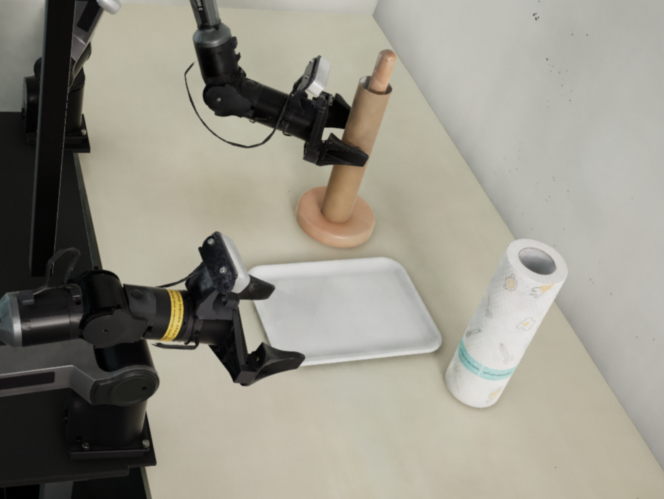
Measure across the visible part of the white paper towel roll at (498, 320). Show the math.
True size ≈ 8.0 cm
Edges: (476, 309), (532, 337)
Size in pixels = √((532 - 476)² + (337 - 309)²) = 63 px
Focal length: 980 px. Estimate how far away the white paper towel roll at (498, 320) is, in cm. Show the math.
Distance = focal length × true size / size in pixels = 980 × 8.0 / 63 = 124.4 cm
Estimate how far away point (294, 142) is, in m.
1.752
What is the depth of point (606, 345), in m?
1.450
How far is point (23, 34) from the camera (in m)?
1.997
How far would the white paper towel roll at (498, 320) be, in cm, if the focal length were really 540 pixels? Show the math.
Distance = focal length × true size / size in pixels = 540 × 8.0 / 63 = 68.6 cm
